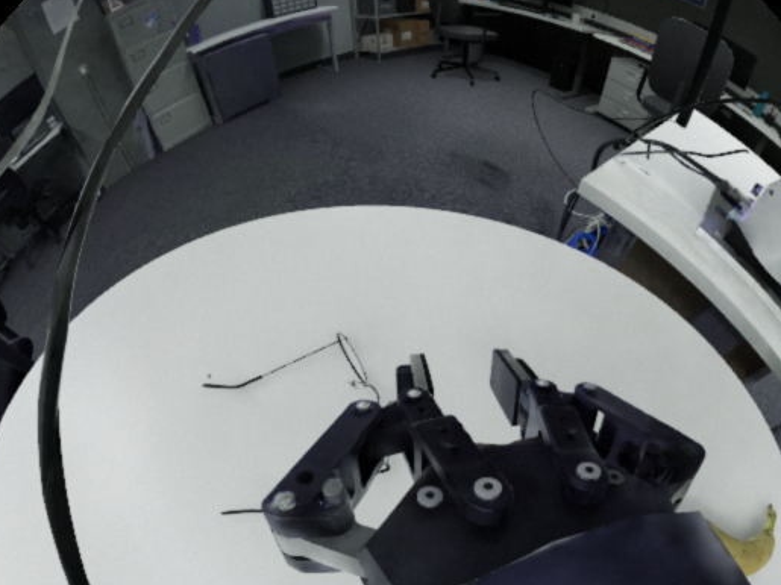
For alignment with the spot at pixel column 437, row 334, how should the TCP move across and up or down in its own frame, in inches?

right 0.5in; down 1.4in

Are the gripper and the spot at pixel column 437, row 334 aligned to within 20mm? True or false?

false

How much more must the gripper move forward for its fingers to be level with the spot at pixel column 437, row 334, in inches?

approx. 5.7in

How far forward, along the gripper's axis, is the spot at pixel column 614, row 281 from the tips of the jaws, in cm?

approx. 18.9cm

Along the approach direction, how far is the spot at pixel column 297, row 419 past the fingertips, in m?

approx. 0.089m

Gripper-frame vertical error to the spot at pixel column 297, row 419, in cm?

down 9.0cm

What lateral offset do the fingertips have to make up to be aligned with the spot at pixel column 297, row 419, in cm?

left 11.1cm

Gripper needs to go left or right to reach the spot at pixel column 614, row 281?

right

